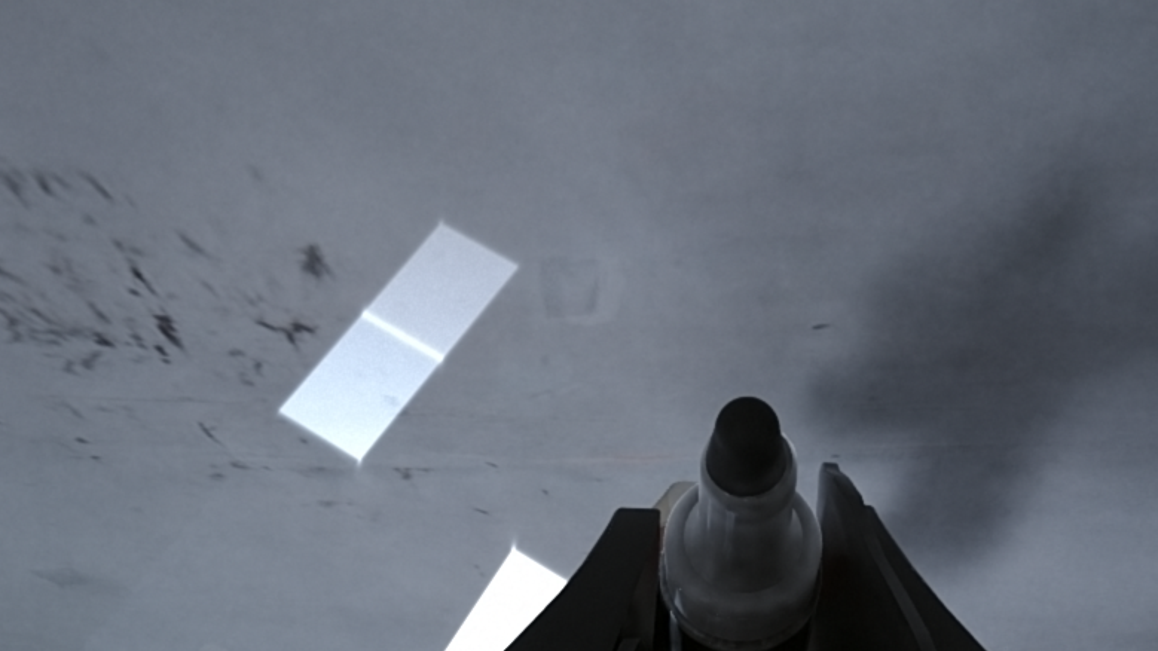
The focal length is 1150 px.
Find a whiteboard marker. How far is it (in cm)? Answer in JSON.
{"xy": [755, 513], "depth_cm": 8.3}
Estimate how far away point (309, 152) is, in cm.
12.1
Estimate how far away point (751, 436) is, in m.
0.08
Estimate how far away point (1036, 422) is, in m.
0.18
